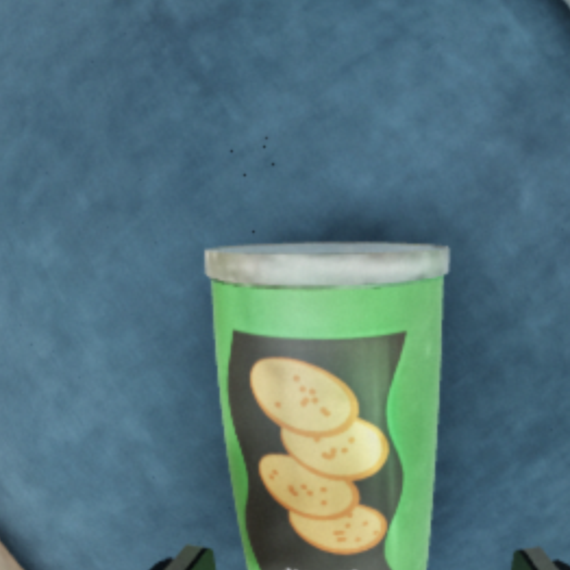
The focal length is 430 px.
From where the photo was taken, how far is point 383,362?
9.6cm

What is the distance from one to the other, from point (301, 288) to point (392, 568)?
88 millimetres

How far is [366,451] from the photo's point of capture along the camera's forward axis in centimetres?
9.8

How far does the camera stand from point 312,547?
10.2 centimetres

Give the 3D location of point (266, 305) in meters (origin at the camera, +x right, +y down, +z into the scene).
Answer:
(-0.004, 0.005, 0.097)

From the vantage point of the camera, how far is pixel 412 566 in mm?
111

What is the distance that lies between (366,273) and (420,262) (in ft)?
0.049

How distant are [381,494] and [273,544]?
0.118 ft

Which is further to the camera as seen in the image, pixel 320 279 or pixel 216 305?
pixel 216 305

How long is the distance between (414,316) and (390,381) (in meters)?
0.016

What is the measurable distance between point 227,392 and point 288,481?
0.092ft

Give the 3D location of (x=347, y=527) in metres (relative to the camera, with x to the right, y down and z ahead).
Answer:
(0.014, 0.063, 0.100)

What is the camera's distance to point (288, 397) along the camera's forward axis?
9.8 centimetres

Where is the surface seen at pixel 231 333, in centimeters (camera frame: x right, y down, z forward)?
(-1.3, 1.2, 10.6)

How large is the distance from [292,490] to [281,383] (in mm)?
29

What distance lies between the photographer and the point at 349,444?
0.097 m

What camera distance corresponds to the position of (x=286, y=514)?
10.4cm

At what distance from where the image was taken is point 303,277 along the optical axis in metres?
0.091

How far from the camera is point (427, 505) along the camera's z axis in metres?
0.114
